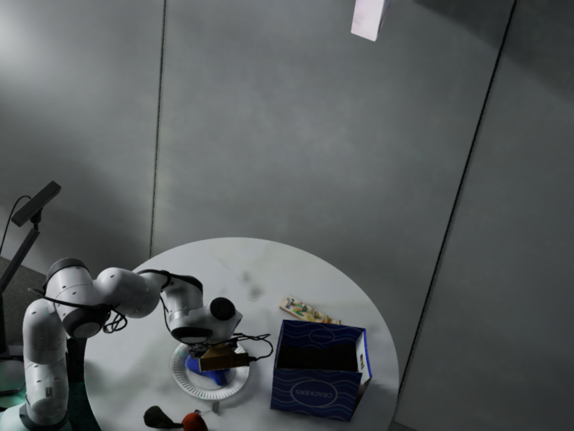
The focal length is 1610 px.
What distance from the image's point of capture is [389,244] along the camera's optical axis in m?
5.10

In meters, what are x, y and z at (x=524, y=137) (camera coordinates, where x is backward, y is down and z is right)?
(-4.507, -0.218, 0.666)

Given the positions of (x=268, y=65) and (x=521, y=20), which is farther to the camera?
(x=268, y=65)

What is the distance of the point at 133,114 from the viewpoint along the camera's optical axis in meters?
5.14

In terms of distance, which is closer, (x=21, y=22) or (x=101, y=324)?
(x=101, y=324)

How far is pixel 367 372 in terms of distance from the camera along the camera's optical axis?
173.82 inches

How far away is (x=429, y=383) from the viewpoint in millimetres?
5563

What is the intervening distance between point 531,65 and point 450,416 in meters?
1.75

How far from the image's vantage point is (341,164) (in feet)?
16.10

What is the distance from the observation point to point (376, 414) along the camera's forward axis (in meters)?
4.58

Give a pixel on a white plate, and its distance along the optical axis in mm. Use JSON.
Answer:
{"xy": [204, 385], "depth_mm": 4583}

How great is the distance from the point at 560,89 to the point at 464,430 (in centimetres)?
175.7

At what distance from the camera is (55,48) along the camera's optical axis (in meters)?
5.05

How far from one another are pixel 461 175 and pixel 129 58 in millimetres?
1088

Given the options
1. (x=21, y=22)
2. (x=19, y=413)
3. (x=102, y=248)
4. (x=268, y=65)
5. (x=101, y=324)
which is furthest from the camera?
(x=102, y=248)

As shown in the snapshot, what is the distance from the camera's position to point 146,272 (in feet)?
13.74

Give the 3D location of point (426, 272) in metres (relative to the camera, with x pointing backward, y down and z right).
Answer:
(-5.121, 0.181, 0.446)

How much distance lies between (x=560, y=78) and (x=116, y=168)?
171.5 centimetres

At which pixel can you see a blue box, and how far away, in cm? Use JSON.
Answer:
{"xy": [332, 360], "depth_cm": 461.5}

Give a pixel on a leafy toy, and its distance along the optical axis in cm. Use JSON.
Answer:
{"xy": [153, 421], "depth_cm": 442.1}
